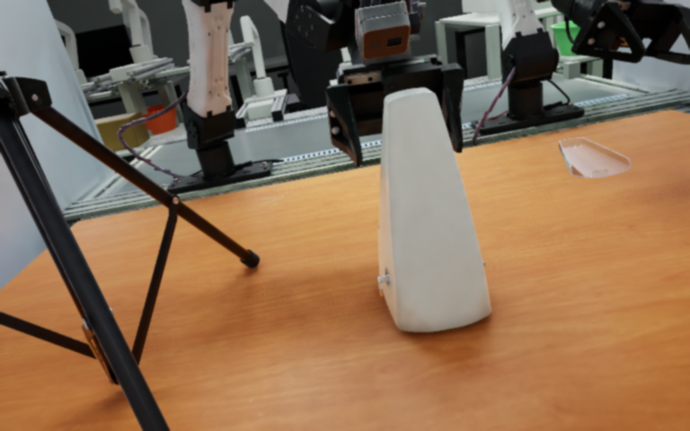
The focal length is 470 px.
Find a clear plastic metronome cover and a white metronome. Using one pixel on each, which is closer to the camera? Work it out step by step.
Clear plastic metronome cover: pixel (595, 157), depth: about 69.6 cm
White metronome: pixel (414, 130), depth: about 37.5 cm
Compare the depths: 37.5 < 69.6
Answer: white metronome
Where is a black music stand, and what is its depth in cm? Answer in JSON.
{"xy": [84, 284], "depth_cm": 27.6}
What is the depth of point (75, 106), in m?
1.063
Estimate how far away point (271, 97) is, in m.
1.577
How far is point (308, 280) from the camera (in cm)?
52.8
